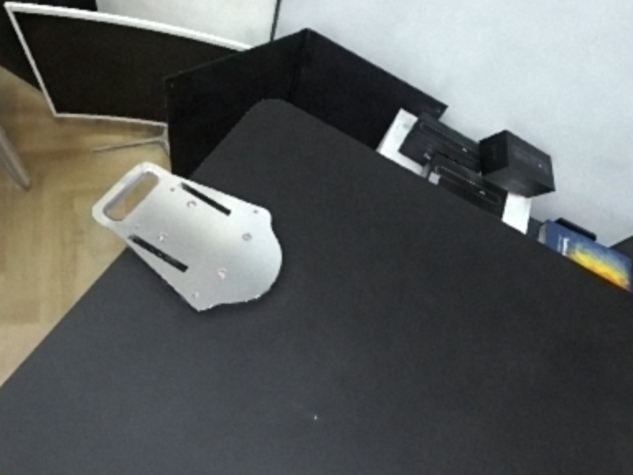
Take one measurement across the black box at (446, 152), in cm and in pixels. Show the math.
True size ≈ 20.1 cm
Edges: (408, 131), (479, 171)
Apparent size = √((479 - 408)² + (171 - 131)²) = 81 px
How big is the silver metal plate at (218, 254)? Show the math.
True size ≈ 28.6 cm
Edges: (130, 171), (266, 293)
Apparent size = √((266 - 130)² + (293 - 171)²) = 183 px
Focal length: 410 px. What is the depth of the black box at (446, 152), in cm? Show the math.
Depth = focal length · true size / apparent size = 410 · 20.1 / 81 = 101.7 cm
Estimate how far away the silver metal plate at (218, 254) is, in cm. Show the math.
Depth = focal length · true size / apparent size = 410 · 28.6 / 183 = 64.1 cm
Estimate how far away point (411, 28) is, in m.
1.05
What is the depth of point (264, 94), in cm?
127.3
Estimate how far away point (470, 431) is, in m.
0.58
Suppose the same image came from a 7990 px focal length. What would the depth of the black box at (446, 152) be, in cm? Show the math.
Depth = focal length · true size / apparent size = 7990 · 20.1 / 81 = 1982.7 cm
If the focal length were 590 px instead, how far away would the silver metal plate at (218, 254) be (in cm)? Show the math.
Depth = focal length · true size / apparent size = 590 · 28.6 / 183 = 92.2 cm
